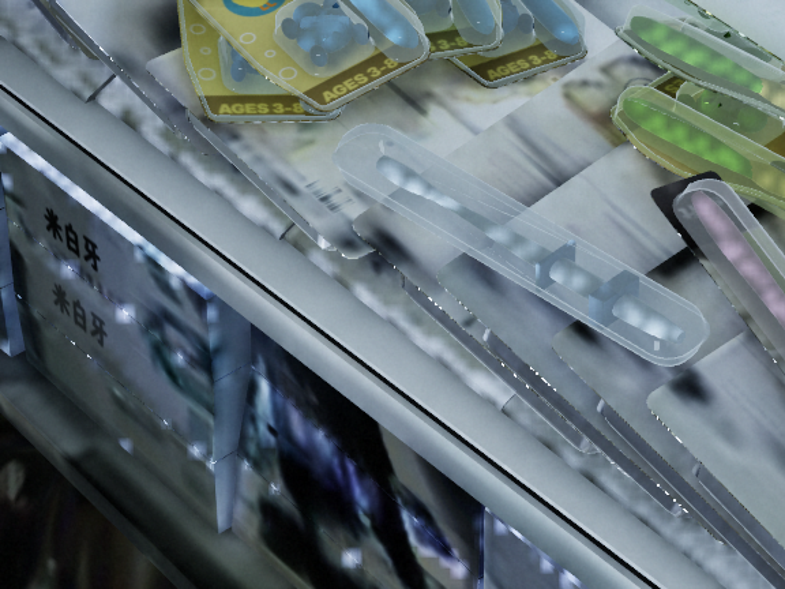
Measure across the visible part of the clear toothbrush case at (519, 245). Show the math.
Actual size ≈ 3.2 cm
Opposite edges: (503, 274), (538, 214)
Apparent size = √((538 - 503)² + (274 - 214)²) = 69 px
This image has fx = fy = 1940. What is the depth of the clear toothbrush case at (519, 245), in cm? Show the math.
Distance from the camera = focal length × actual size / apparent size = 1940 × 3.2 / 69 = 90.0 cm
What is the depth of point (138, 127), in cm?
109.2
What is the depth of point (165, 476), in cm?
128.3
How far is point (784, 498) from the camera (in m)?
0.785
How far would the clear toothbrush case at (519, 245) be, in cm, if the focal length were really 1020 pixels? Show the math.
Distance from the camera = focal length × actual size / apparent size = 1020 × 3.2 / 69 = 47.3 cm
